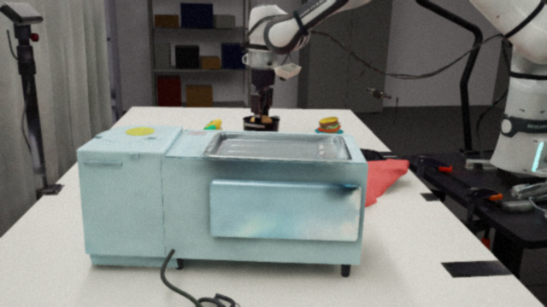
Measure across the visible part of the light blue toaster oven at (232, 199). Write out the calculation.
True span ≈ 44.5 cm
Edges: (80, 193), (364, 206)
Apparent span = sqrt((364 - 80)^2 + (206 - 193)^2) = 284 px
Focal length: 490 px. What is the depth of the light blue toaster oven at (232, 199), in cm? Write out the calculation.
Depth = focal length * true span / apparent span = 490 * 44.5 / 284 = 76.8 cm
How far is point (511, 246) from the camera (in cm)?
134.2
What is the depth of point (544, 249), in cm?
259.2
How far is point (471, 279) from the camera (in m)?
0.81
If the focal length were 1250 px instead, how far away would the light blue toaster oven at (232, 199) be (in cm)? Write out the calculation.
Depth = focal length * true span / apparent span = 1250 * 44.5 / 284 = 195.9 cm
